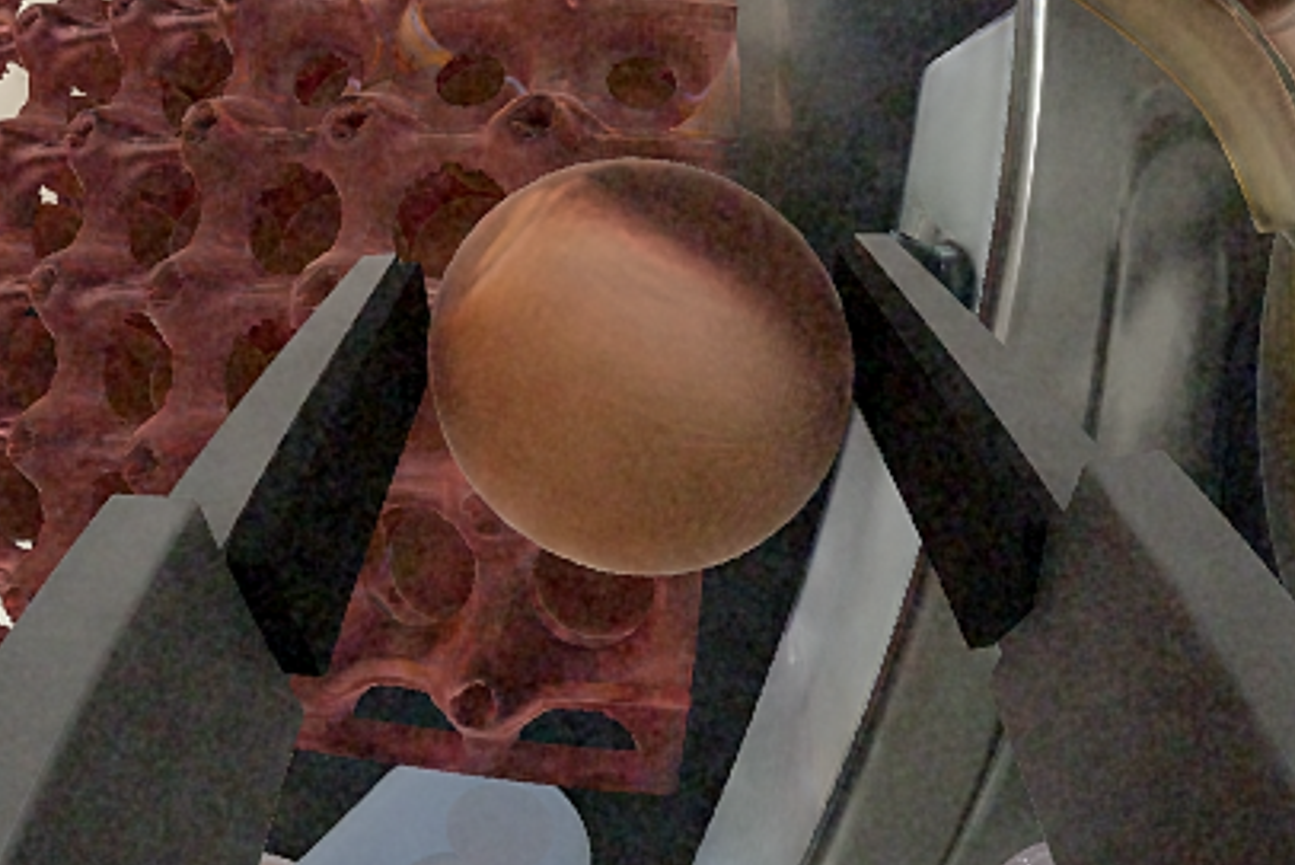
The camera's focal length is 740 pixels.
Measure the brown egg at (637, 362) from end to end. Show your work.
True size ≈ 3.8 cm
Edges: (488, 213), (790, 516)
Size in the image = √((790 - 488)² + (516 - 213)²) = 428 px
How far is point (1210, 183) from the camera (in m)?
0.21
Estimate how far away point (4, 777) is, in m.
0.02
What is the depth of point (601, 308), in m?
0.06
